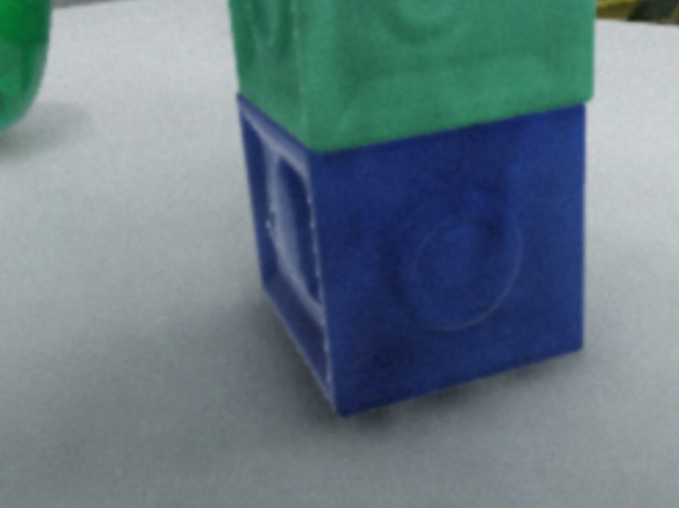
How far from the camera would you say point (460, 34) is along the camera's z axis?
11.2cm

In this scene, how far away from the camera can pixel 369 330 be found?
13.0cm

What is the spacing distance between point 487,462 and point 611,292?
65mm

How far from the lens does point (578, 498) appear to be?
0.119 m

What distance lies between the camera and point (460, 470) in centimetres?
12.5

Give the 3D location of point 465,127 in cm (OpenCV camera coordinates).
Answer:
(2.1, -2.3, 11.9)

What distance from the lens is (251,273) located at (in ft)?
0.621

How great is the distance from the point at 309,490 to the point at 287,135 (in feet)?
0.196

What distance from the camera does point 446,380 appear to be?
0.457ft

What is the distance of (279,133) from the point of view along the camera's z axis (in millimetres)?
126

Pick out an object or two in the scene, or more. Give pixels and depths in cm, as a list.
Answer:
- blue block (391, 262): 12.7 cm

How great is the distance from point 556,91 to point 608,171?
0.420 feet

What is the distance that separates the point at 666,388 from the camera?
0.461ft

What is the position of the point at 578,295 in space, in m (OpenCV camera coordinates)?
(0.046, 0.006, 0.143)
